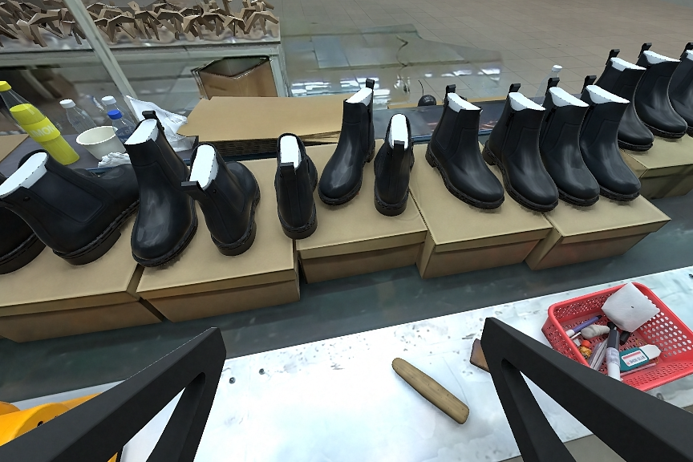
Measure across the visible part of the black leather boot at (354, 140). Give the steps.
Physical size ≈ 29.2 cm
Edges: (335, 206), (373, 79)
Apparent size = √((373 - 335)² + (206 - 79)²) = 133 px
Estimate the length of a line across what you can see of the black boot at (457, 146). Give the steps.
Physical size ≈ 24.3 cm
Edges: (445, 97), (472, 206)
Apparent size = √((472 - 445)² + (206 - 97)²) = 112 px
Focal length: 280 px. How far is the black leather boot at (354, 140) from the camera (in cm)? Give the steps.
Distance = focal length · physical size / apparent size = 280 · 29.2 / 133 = 61.5 cm
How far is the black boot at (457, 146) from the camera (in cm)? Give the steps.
Distance = focal length · physical size / apparent size = 280 · 24.3 / 112 = 60.8 cm
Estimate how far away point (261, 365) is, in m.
0.484
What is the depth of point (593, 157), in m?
0.627
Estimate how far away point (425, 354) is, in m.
0.502
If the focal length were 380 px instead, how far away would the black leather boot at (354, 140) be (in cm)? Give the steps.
Distance = focal length · physical size / apparent size = 380 · 29.2 / 133 = 83.4 cm
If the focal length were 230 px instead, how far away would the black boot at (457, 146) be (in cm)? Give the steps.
Distance = focal length · physical size / apparent size = 230 · 24.3 / 112 = 49.9 cm
